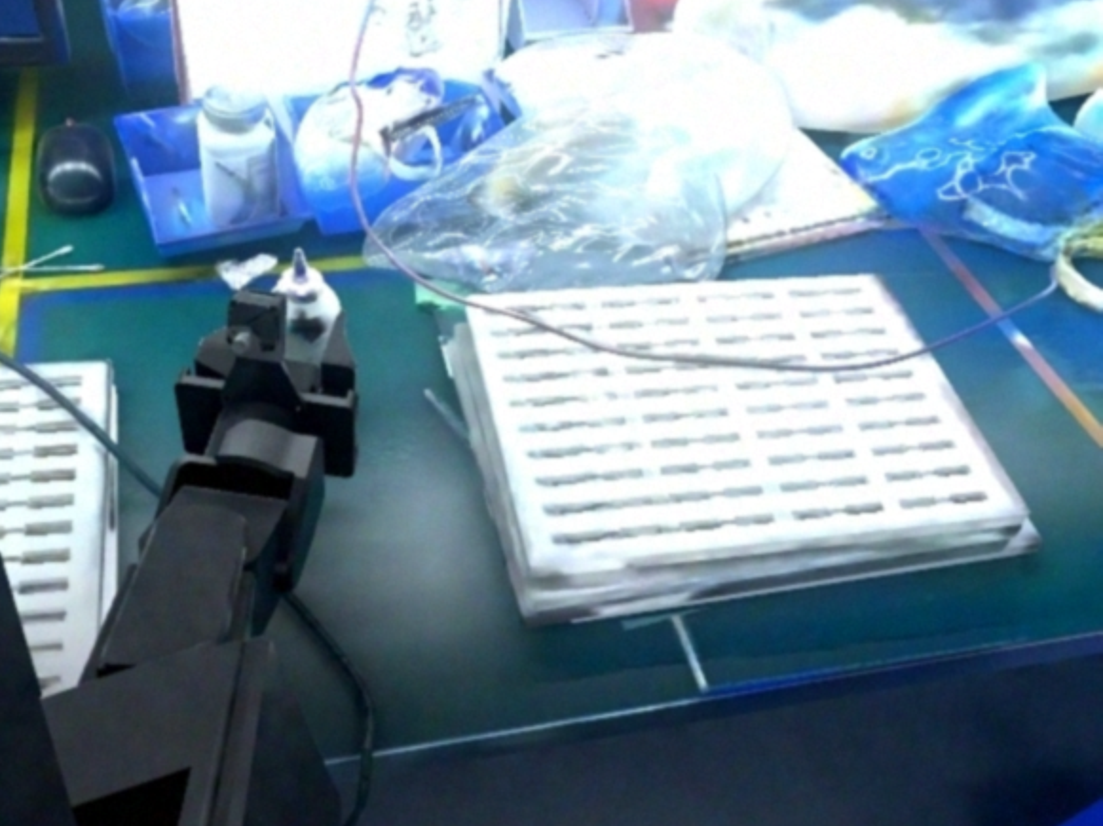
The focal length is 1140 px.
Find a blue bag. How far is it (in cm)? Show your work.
Position in the image: (1024, 194)
Opposite edges: (909, 225), (1087, 133)
Size in pixels = √((1087 - 909)² + (225 - 133)²) = 200 px
Physical size ≈ 17.0 cm
Depth = focal length · physical size / size in pixels = 1140 · 17.0 / 200 = 96.9 cm
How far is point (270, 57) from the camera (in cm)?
85.2
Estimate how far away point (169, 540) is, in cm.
51.6
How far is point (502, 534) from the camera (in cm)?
68.1
